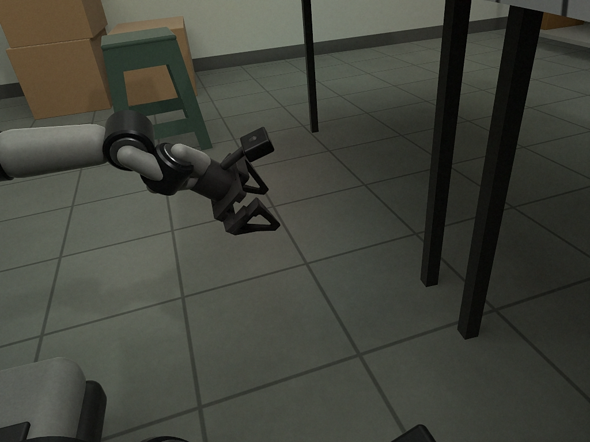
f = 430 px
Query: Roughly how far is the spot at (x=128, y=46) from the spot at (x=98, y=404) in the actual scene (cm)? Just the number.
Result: 134
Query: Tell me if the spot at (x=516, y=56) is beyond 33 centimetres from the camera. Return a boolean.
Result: True
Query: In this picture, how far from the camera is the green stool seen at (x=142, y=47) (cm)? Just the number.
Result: 164
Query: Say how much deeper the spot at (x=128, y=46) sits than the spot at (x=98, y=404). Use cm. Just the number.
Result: 89
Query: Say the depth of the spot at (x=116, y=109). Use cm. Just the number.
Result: 169
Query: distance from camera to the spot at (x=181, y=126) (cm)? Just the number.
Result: 180
